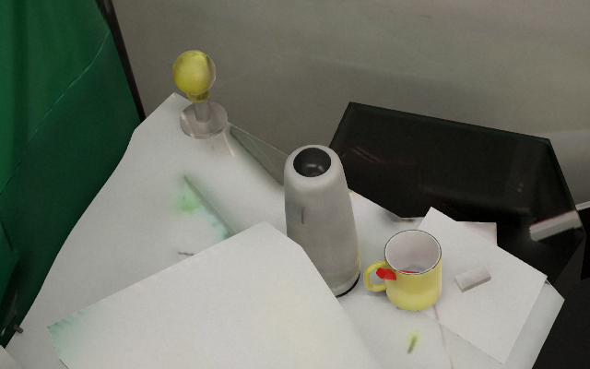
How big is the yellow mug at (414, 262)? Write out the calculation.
Physical size ≈ 11.7 cm
Opposite edges: (391, 301), (431, 234)
Size in pixels = sqrt((431 - 391)^2 + (301 - 234)^2) = 78 px
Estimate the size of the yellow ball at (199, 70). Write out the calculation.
Physical size ≈ 7.0 cm
Opposite edges: (179, 88), (212, 60)
Size in pixels = sqrt((212 - 179)^2 + (88 - 60)^2) = 43 px
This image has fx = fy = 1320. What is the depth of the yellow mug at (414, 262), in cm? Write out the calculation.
Distance = focal length * physical size / size in pixels = 1320 * 11.7 / 78 = 198.0 cm
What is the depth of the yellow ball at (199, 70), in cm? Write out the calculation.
Distance = focal length * physical size / size in pixels = 1320 * 7.0 / 43 = 214.9 cm
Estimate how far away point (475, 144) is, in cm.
235.5
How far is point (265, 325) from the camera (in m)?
1.63
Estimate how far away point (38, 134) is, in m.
1.91
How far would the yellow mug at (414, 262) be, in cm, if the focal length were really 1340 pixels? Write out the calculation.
Distance = focal length * physical size / size in pixels = 1340 * 11.7 / 78 = 201.0 cm
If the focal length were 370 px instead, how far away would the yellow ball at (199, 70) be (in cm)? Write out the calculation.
Distance = focal length * physical size / size in pixels = 370 * 7.0 / 43 = 60.2 cm
